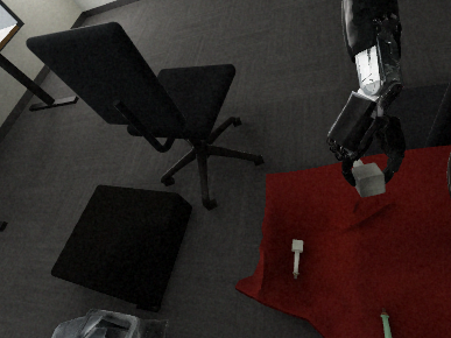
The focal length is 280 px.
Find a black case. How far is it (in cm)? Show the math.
Location: (98, 252)
Edges: (104, 293), (144, 190)
Size in the image = sqrt((144 - 104)**2 + (293 - 190)**2) = 110 px
Real size ~ 54.3 cm
Depth = focal length * real size / size in the image = 280 * 54.3 / 110 = 138.2 cm
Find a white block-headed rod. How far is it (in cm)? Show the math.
Location: (366, 175)
Edges: (366, 164), (373, 195)
Size in the image = sqrt((373 - 366)**2 + (195 - 164)**2) = 32 px
Real size ~ 5.6 cm
Depth = focal length * real size / size in the image = 280 * 5.6 / 32 = 49.0 cm
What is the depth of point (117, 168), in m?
2.003
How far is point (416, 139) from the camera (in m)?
1.339
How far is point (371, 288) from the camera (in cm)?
90.2
